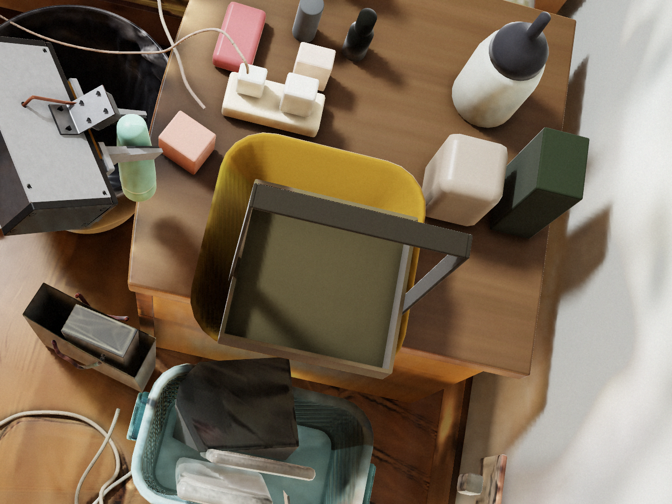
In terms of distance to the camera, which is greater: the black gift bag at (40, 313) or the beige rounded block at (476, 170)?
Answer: The black gift bag
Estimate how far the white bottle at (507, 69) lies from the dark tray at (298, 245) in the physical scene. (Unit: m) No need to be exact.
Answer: 0.29 m
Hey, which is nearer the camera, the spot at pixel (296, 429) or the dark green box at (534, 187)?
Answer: The dark green box at (534, 187)
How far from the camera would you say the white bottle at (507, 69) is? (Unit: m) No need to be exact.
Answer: 1.00 m
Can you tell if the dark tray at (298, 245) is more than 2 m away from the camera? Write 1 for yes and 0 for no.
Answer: 0
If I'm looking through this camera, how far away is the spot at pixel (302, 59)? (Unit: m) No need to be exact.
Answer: 1.03 m
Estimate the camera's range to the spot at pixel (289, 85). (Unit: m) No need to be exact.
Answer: 1.00 m
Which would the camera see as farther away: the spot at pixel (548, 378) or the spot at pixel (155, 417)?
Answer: The spot at pixel (155, 417)
